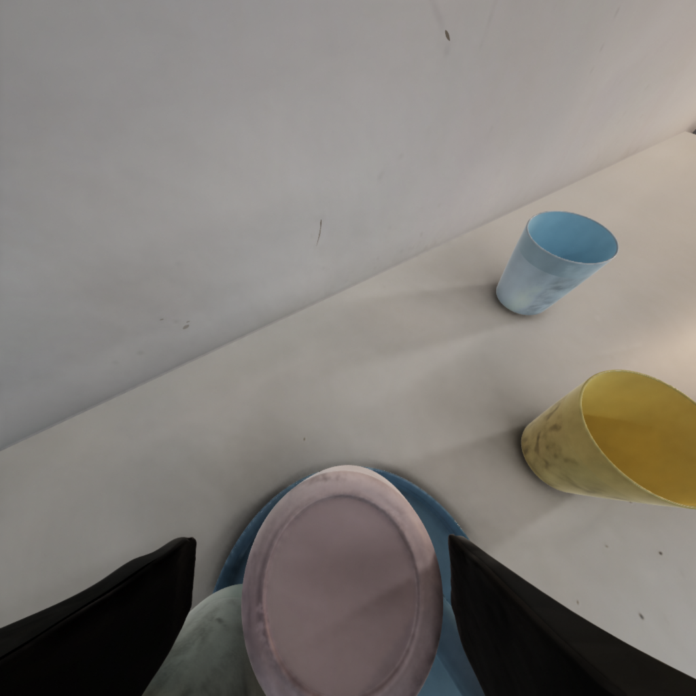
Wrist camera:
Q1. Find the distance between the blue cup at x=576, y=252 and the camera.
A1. Roughly 26.4 cm from the viewpoint.

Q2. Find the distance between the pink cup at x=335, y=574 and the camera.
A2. Roughly 7.2 cm from the viewpoint.

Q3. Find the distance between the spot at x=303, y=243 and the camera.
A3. Roughly 23.5 cm from the viewpoint.

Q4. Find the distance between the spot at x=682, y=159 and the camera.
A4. Roughly 47.0 cm from the viewpoint.

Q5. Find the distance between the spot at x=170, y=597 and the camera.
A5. Roughly 7.0 cm from the viewpoint.

